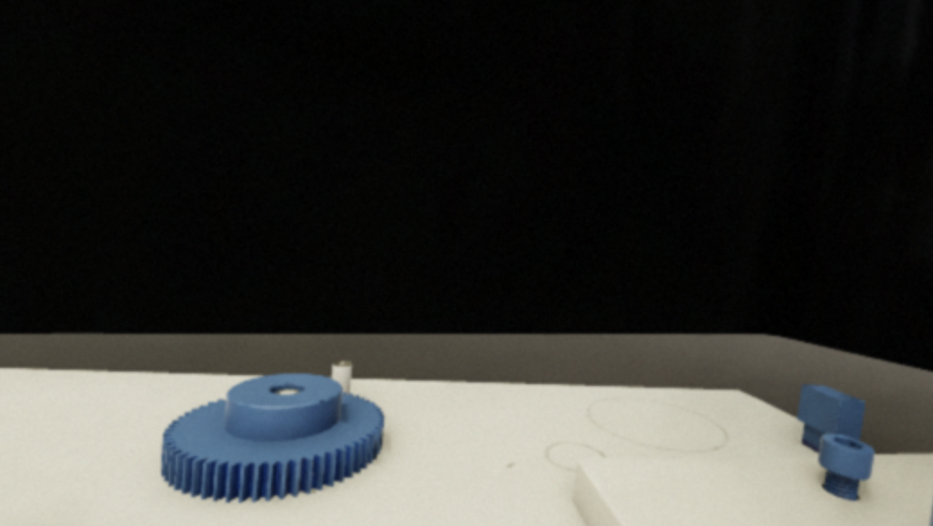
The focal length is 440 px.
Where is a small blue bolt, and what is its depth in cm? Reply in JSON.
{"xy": [845, 464], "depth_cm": 12.4}
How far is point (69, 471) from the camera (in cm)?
12.2
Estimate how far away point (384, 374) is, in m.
0.256
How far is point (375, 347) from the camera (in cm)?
31.4
